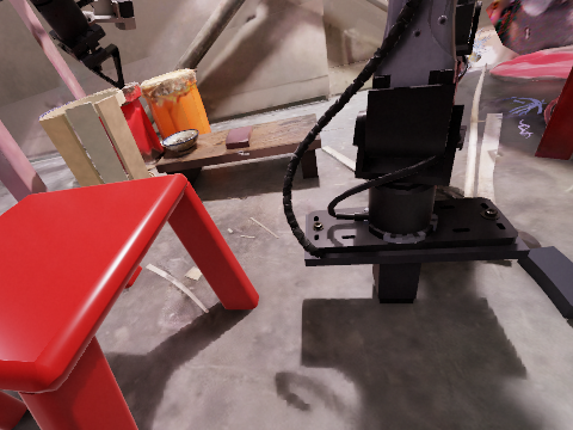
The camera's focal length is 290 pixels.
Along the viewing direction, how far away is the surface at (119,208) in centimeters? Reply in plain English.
The surface at (119,208) lies at roughly 28.2 cm from the camera.

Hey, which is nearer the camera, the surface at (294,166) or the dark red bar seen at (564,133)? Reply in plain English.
The surface at (294,166) and the dark red bar seen at (564,133) differ in depth, and the closer of them is the surface at (294,166).

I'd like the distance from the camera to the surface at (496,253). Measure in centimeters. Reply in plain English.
Measured from the camera, the surface at (496,253) is 30.6 cm away.

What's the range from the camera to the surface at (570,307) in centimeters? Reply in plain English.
The z-distance from the camera to the surface at (570,307) is 34.8 cm.

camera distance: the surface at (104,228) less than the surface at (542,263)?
Yes

